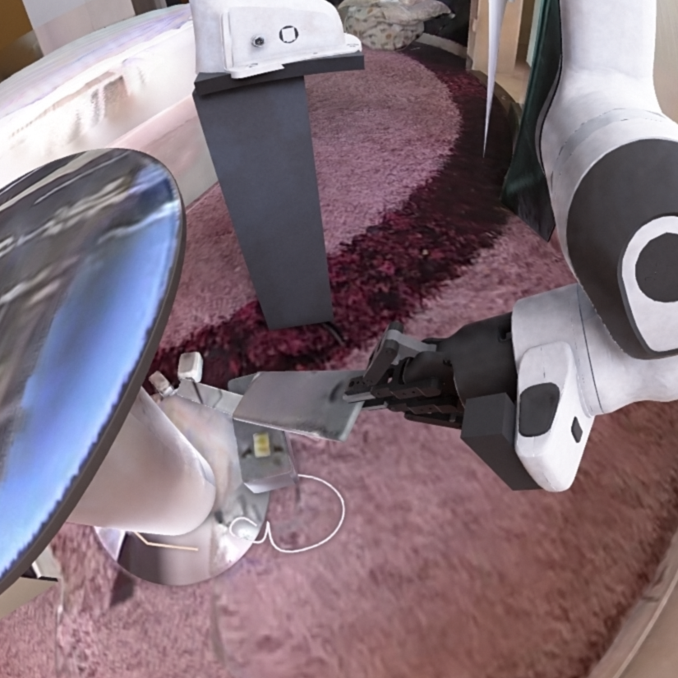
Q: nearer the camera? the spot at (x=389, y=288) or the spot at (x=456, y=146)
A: The spot at (x=389, y=288)
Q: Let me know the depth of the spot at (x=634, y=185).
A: 108 millimetres
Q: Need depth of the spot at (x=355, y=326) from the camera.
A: 816 millimetres
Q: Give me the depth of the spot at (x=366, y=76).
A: 1715 millimetres
